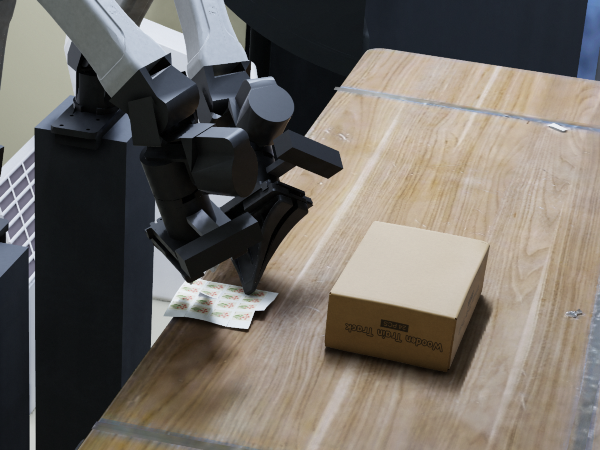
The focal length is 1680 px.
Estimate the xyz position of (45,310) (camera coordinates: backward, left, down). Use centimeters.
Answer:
(-253.5, 38.5, 12.9)

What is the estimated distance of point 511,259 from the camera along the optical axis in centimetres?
211.9

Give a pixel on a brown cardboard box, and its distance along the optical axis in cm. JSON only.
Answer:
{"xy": [378, 298], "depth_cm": 184.4}

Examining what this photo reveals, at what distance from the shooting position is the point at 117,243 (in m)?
2.46

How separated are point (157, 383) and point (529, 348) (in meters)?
0.43

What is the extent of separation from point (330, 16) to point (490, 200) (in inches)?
54.13

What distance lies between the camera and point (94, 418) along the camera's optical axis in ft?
8.51

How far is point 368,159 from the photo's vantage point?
2.38 metres

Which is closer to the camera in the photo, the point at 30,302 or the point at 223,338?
the point at 223,338

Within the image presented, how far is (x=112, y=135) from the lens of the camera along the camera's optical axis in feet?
7.89

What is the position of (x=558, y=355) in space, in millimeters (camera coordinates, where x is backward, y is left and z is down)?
(-1903, -293, 148)

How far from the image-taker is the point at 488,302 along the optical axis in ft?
6.59

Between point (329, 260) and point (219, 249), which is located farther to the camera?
point (329, 260)

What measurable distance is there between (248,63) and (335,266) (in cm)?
27.4

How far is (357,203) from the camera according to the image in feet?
7.36

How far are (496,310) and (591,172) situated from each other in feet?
1.54

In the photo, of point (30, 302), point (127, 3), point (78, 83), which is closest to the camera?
point (127, 3)

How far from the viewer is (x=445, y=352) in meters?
1.84
